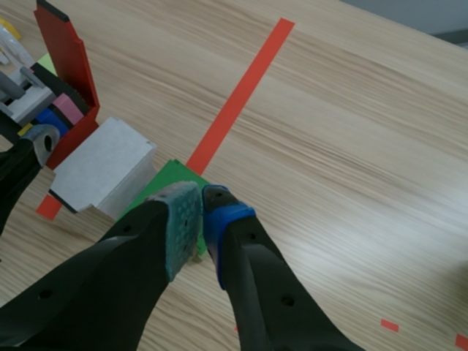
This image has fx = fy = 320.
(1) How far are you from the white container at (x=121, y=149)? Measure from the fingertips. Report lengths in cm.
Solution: 14.8cm.
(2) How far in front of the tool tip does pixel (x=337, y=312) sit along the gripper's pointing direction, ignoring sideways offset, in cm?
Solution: 6.4cm.
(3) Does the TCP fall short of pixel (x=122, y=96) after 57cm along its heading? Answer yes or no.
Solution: No.
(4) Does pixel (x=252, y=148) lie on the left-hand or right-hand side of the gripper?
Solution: Right.
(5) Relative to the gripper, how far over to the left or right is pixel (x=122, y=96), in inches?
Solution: 4.5in left.
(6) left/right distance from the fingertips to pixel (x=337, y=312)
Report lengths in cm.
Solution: 10.2cm right.
